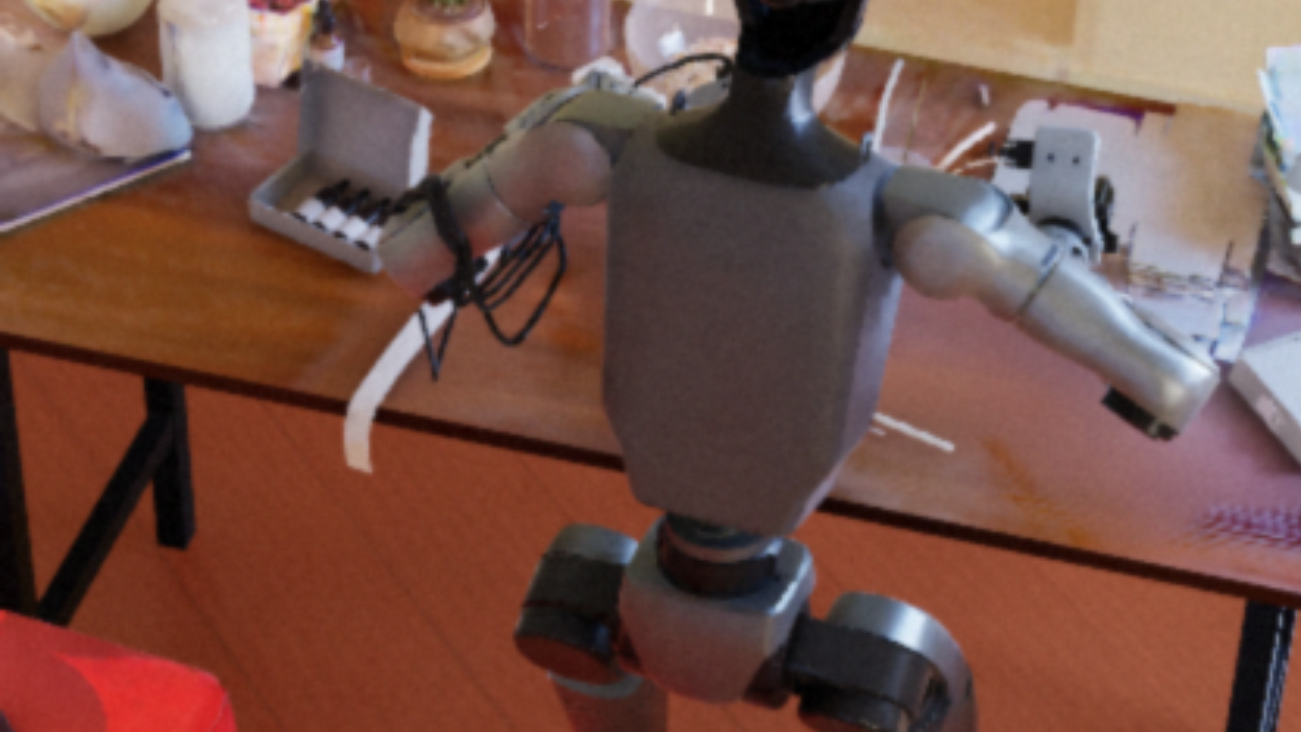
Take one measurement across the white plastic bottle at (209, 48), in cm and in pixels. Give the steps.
Actual size ≈ 7.3 cm
Opposite edges: (162, 52), (249, 45)
Size in pixels = √((249 - 162)² + (52 - 45)²) = 87 px
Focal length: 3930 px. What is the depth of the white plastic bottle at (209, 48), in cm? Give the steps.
Distance = focal length × actual size / size in pixels = 3930 × 7.3 / 87 = 329.8 cm
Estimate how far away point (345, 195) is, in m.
3.303
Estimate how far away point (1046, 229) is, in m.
2.999
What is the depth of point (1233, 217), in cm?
335.5
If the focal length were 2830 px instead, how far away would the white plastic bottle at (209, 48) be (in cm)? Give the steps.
Distance = focal length × actual size / size in pixels = 2830 × 7.3 / 87 = 237.5 cm
